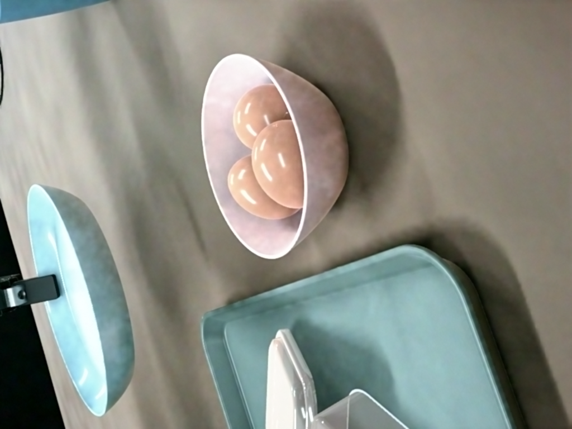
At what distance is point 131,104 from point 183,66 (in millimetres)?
147

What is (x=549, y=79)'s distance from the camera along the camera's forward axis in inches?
9.97

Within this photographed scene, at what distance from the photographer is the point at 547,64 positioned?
0.25 metres

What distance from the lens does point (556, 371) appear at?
28.2cm

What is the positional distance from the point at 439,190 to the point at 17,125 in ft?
3.57

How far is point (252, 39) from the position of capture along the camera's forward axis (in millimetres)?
435

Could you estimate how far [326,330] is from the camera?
43.3cm

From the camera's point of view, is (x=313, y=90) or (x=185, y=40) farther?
(x=185, y=40)

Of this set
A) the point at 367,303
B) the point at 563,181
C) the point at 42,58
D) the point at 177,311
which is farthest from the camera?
the point at 42,58

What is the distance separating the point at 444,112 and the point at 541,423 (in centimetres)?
14.9

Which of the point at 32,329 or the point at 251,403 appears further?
the point at 32,329

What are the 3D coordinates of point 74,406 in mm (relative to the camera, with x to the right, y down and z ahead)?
(-453, 411, 1397)

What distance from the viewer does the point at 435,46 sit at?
299mm

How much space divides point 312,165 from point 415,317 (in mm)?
100

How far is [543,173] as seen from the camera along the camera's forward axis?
26.6cm

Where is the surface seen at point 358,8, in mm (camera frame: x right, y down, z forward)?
(38, -107, 339)

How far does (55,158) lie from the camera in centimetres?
101.8
